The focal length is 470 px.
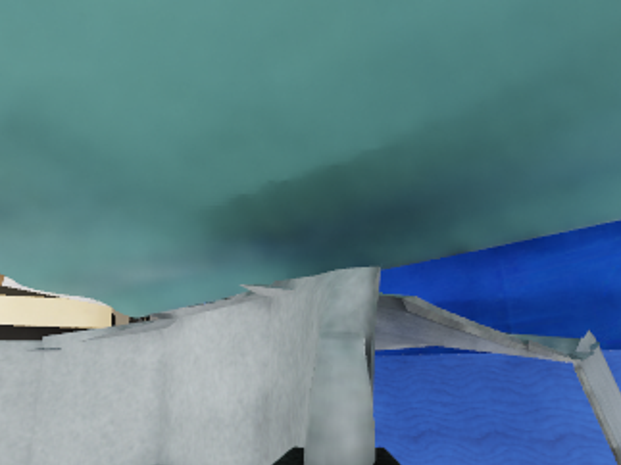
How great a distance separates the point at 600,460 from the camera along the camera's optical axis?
0.366 m

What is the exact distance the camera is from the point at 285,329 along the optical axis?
0.565 feet

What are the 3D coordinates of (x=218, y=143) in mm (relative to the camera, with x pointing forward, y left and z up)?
(344, 64, 68)

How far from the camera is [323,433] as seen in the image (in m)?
0.090

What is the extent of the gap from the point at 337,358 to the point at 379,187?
28.2 centimetres

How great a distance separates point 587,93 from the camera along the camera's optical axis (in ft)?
0.839

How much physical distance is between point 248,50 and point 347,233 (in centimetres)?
23.6

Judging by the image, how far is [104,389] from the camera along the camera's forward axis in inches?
10.29

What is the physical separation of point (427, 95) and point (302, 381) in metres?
0.199

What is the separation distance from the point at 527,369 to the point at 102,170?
0.401 m

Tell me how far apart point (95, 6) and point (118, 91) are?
66 millimetres

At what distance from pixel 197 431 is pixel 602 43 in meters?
0.275

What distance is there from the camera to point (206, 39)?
0.257 metres

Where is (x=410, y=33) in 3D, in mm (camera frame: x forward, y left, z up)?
(235, -55, 108)

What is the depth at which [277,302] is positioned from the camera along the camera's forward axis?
0.602 feet

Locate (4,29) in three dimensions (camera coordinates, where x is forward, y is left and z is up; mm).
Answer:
(268, 166, 114)

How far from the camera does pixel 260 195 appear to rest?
0.402m

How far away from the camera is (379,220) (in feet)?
1.407
